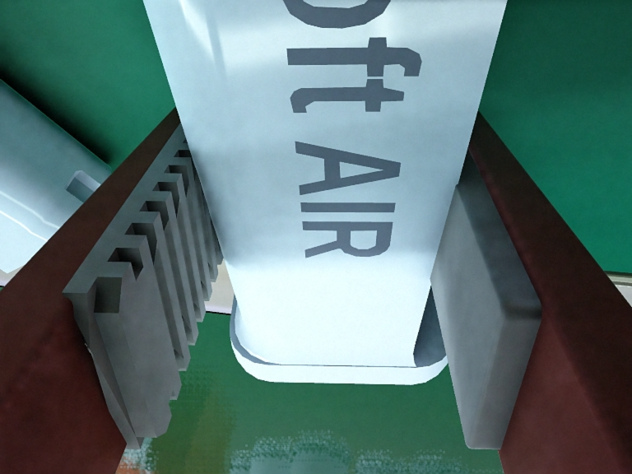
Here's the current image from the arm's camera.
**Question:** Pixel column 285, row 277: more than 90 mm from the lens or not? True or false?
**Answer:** false

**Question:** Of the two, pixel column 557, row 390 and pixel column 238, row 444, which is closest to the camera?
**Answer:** pixel column 557, row 390

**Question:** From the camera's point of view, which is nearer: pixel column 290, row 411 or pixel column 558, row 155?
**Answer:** pixel column 558, row 155

